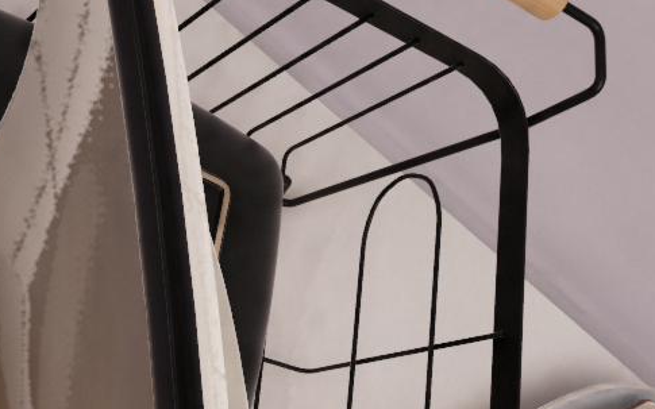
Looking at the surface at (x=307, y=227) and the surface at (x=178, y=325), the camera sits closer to the surface at (x=178, y=325).
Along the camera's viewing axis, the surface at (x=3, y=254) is 270 millimetres out.
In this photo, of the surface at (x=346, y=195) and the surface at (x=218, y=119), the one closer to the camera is the surface at (x=218, y=119).
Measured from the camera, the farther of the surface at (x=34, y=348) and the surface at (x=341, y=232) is the surface at (x=341, y=232).
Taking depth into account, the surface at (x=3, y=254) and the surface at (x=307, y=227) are 341 millimetres apart.
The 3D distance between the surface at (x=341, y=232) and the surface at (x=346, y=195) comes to 24 millimetres.
